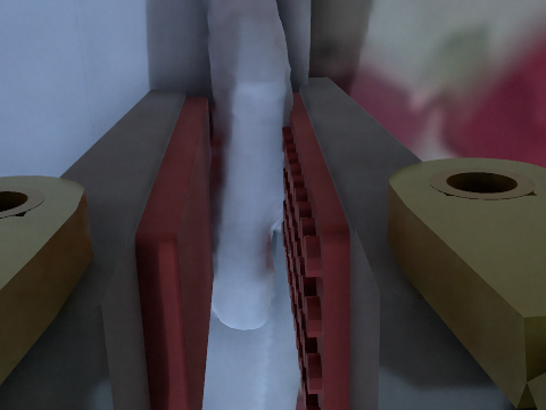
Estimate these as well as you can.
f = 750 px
Prompt: How much distance separates the camera from the surface at (523, 362)? Measure in inches. Number only.
Response: 1.1

Prompt: is the surface at (216, 93) closer than 9 inches to the camera
Response: yep

Prompt: What distance separates the surface at (18, 0) from the camera? Measure in inches. Number only.
Response: 3.9

Prompt: Tell me the distance from the viewpoint to the surface at (258, 386). Measure in inches. Number only.
Response: 4.5

